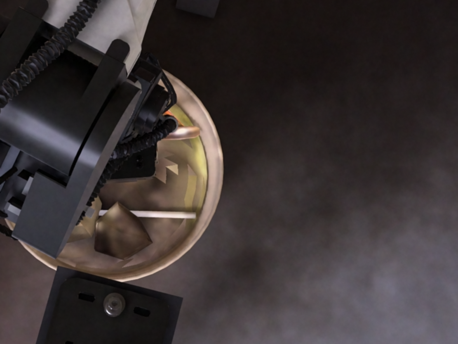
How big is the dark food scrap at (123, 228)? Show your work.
Physical size: about 5.1 cm
Edges: (94, 248), (140, 218)
Size in pixels = sqrt((140 - 94)^2 + (248 - 218)^2) = 55 px
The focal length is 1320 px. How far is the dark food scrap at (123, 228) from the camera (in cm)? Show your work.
Distance = focal length * physical size / size in pixels = 1320 * 5.1 / 55 = 122.4 cm
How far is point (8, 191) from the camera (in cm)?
79.6
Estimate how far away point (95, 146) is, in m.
0.714
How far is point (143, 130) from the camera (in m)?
1.009
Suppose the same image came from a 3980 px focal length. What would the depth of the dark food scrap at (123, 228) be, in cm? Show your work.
Distance = focal length * physical size / size in pixels = 3980 * 5.1 / 55 = 369.1 cm
